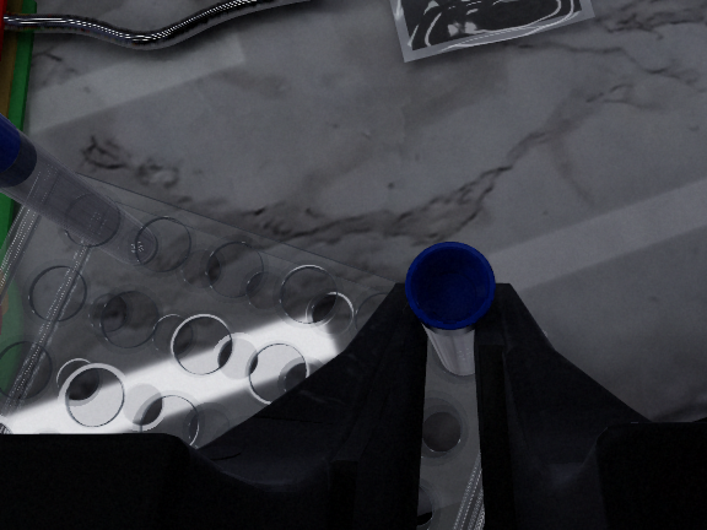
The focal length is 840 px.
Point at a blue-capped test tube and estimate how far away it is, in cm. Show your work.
Pixel: (86, 214)
Edges: (38, 214), (72, 170)
Apparent size = sqrt((72 - 38)^2 + (214 - 170)^2) = 56 px
Physical size ≈ 1.2 cm
Depth = focal length * physical size / apparent size = 840 * 1.2 / 56 = 18.0 cm
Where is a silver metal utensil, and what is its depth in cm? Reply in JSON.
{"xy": [173, 31], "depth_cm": 24.0}
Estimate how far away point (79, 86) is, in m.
0.25
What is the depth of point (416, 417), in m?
0.13
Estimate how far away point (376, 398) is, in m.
0.09
